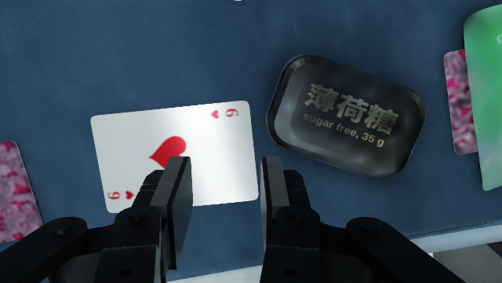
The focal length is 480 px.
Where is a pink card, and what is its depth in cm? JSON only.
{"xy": [452, 66], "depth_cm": 25.1}
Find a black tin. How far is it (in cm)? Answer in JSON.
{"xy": [344, 120], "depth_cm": 23.4}
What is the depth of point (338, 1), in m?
0.246
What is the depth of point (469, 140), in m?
0.260
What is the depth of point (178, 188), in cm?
14.5
